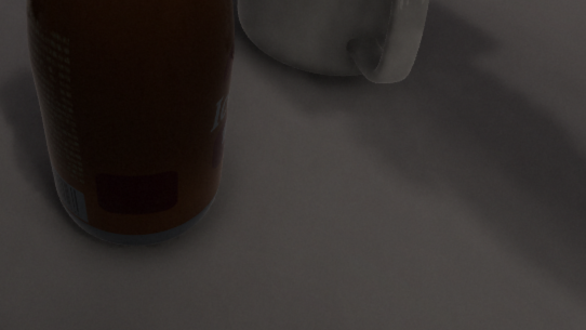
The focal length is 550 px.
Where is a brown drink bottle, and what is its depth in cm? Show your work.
Pixel: (161, 96)
Endpoints: (27, 30), (234, 30)
Apparent size = 234 − 27 = 207 px
Physical size ≈ 5.3 cm
Depth = focal length × physical size / apparent size = 550 × 5.3 / 207 = 14.1 cm
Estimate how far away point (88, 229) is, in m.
0.182
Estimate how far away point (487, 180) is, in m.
0.227
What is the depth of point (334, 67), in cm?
25.8
